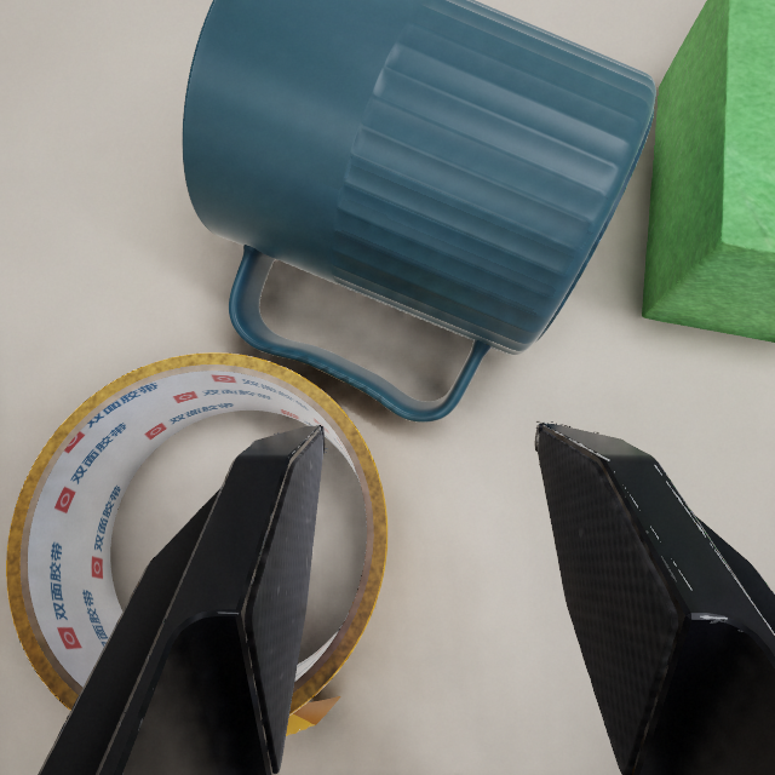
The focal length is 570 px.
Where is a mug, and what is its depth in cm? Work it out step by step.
Pixel: (363, 168)
Opposite edges: (185, 101), (584, 271)
Size in pixels = sqrt((584 - 185)**2 + (271 - 101)**2) = 434 px
Actual size ~ 9.6 cm
Depth = focal length * actual size / size in pixels = 570 * 9.6 / 434 = 12.6 cm
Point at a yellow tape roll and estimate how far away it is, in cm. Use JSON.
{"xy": [50, 618], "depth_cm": 12.9}
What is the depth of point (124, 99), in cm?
21.3
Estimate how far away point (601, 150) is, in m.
0.12
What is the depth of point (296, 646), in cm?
7.6
